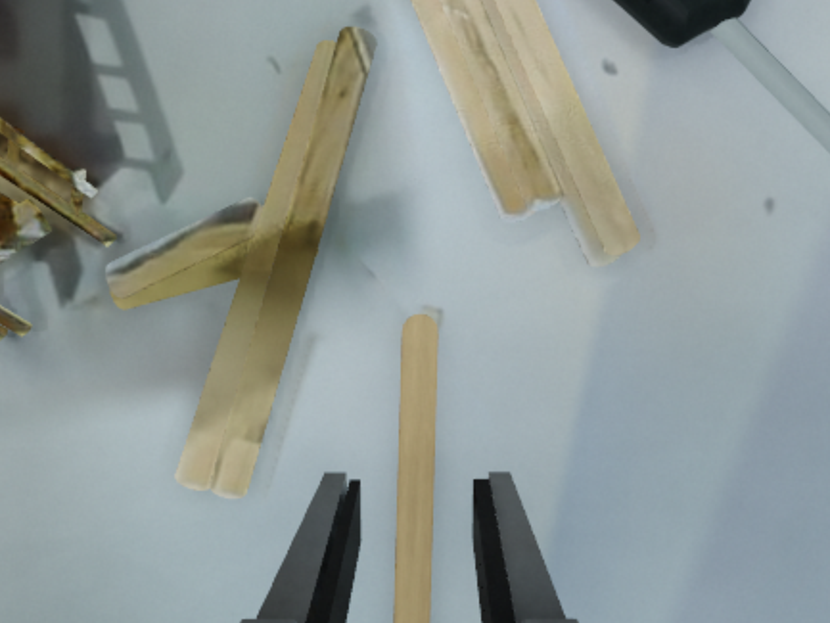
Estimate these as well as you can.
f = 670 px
Please give the three-axis offset from the jaws to the wooden craft stick at (198, 246).
Answer: Left: 2.6 inches, then up: 1.6 inches, then forward: 3.0 inches.
Which way is the spot at pixel (225, 415), left or right of the gripper jaws?
Answer: Left.
Relative move from jaws to the wooden popsicle stick at (415, 508)?
Answer: Left: 0.1 inches, then down: 1.4 inches, then forward: 2.6 inches.
Is the gripper lined up with the spot at pixel (405, 556) to within 1 inch?
Answer: No.
How far in front of the tool tip does the spot at pixel (225, 415) sit along the tool axis, ignoring sideways offset?
Answer: 2.8 inches.
What's the approach-axis offset to the spot at pixel (405, 556) from the fingertips?
Answer: 2.6 inches.
